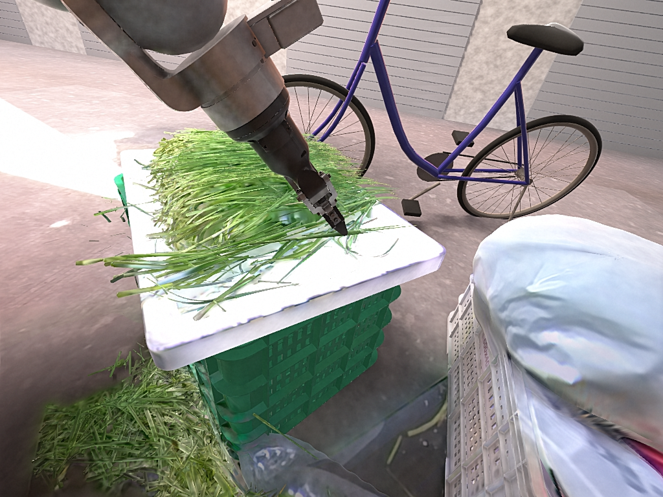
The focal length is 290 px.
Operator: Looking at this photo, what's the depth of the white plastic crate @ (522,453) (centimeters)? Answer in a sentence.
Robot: The white plastic crate @ (522,453) is at a depth of 36.1 cm.
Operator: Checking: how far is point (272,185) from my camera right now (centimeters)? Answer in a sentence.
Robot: Point (272,185) sits 54.0 cm from the camera.
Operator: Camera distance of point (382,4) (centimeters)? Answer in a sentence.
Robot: Point (382,4) appears at a camera distance of 89.9 cm.
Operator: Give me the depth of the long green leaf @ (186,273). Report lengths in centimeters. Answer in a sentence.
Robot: The long green leaf @ (186,273) is at a depth of 37.0 cm.
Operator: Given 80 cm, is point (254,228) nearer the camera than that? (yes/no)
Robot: yes
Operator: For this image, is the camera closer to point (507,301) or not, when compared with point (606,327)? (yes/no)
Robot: no
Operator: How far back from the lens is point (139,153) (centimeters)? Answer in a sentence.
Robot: Point (139,153) appears at a camera distance of 67.4 cm.
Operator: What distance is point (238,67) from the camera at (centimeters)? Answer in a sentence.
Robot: From where the picture was taken, point (238,67) is about 21.7 cm away.
